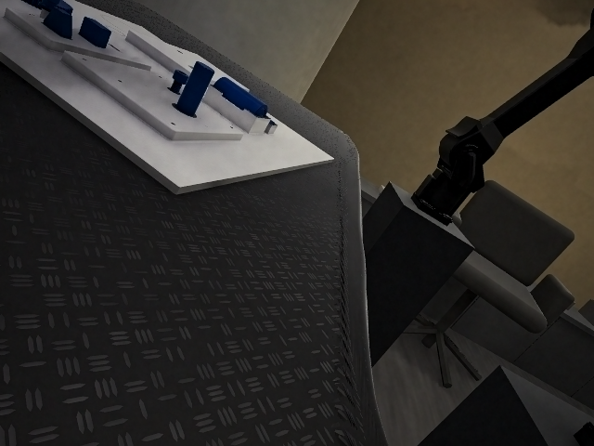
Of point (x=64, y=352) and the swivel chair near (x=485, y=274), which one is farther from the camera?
swivel chair near (x=485, y=274)

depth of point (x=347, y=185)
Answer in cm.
54.0

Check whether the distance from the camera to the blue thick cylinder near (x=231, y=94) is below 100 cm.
Yes

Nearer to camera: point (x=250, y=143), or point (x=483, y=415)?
point (x=483, y=415)

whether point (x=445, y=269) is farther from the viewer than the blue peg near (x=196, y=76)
Yes

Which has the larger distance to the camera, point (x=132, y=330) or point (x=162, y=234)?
point (x=162, y=234)

